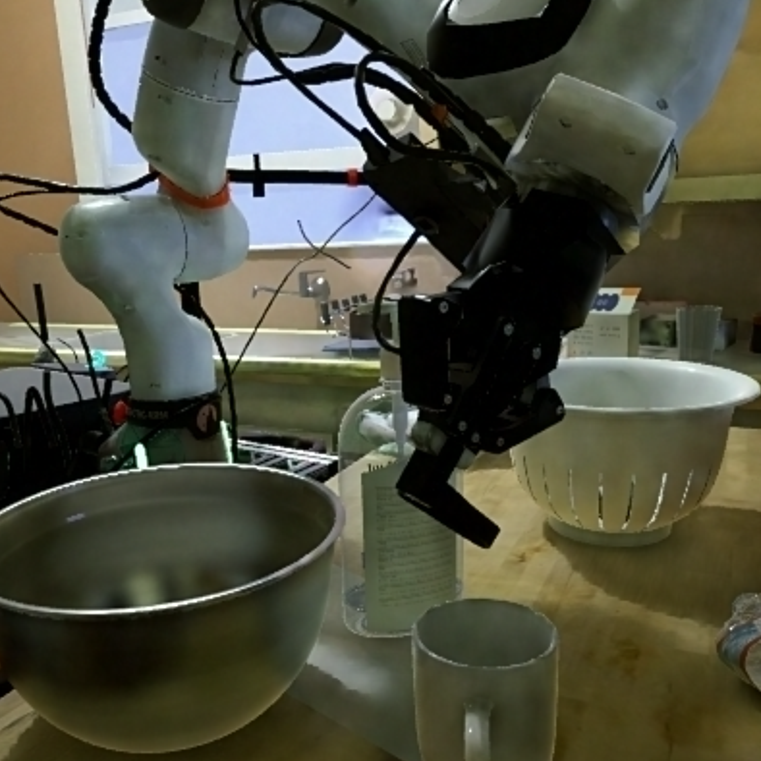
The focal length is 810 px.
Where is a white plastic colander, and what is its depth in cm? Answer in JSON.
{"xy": [651, 429], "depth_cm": 72.5}
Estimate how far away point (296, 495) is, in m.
0.631
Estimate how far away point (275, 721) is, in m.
0.554
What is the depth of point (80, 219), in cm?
90.6
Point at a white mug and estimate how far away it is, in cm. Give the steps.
Pixel: (458, 698)
Edges: (415, 704), (556, 704)
Apparent size = 556 - 415 = 141 px
Actual size ≈ 7.8 cm
Distance from the camera = focal length * actual size / apparent size = 810 * 7.8 / 141 = 44.8 cm
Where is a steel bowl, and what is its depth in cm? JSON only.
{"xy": [128, 611], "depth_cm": 42.9}
